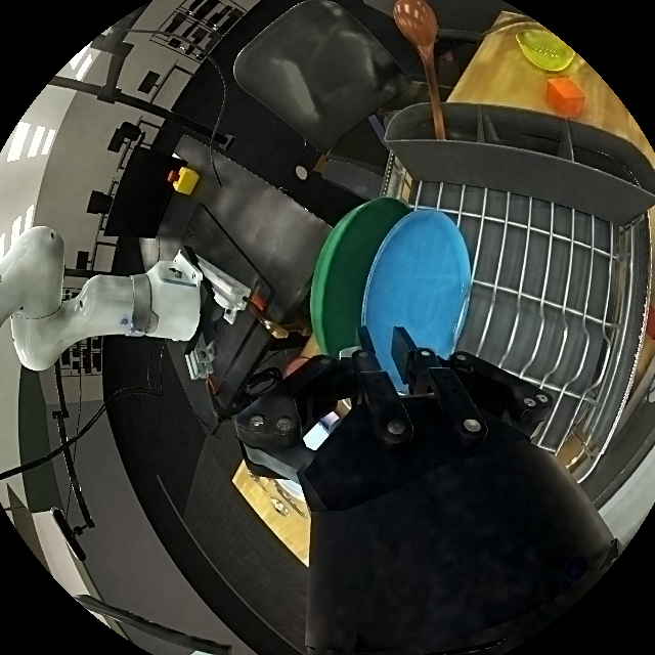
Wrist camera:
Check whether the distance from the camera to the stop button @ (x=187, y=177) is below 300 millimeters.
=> no
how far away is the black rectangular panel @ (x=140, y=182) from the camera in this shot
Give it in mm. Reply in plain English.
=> Roughly 638 millimeters.
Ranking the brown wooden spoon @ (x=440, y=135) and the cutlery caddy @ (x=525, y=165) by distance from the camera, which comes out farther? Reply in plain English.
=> The farther one is the brown wooden spoon.
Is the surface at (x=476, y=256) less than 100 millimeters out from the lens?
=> no
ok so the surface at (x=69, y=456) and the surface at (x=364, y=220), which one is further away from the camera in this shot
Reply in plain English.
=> The surface at (x=69, y=456) sits farther back.
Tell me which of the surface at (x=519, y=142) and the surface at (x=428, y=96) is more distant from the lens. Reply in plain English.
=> The surface at (x=428, y=96) is further away.
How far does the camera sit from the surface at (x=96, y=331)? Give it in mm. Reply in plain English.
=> About 316 millimeters.
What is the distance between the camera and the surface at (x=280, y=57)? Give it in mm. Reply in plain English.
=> Around 437 millimeters.
